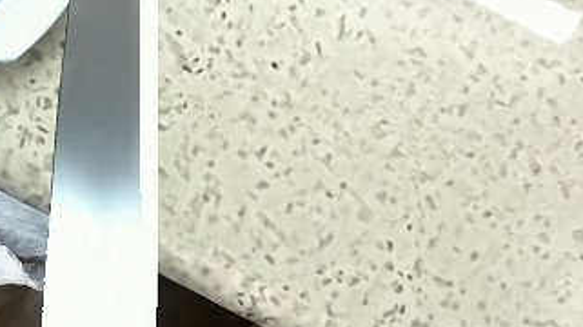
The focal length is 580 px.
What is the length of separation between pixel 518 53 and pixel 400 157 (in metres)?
0.049

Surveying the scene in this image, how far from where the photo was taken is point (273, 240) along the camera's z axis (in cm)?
17.9

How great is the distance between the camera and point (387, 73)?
190 millimetres

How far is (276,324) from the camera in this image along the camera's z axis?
0.599 feet

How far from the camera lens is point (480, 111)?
196 mm

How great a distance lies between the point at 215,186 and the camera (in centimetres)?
17.5

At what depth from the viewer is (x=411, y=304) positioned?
18.8cm

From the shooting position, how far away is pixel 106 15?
73 mm

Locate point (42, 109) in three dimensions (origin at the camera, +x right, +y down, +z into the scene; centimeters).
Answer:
(-7.5, -1.6, 16.3)

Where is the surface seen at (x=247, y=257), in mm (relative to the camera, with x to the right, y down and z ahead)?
(-15, 28, 177)

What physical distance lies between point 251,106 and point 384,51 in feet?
0.145

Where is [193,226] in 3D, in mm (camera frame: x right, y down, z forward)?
(-31, 19, 173)

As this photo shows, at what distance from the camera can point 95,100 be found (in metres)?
0.072

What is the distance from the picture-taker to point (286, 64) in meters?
0.182
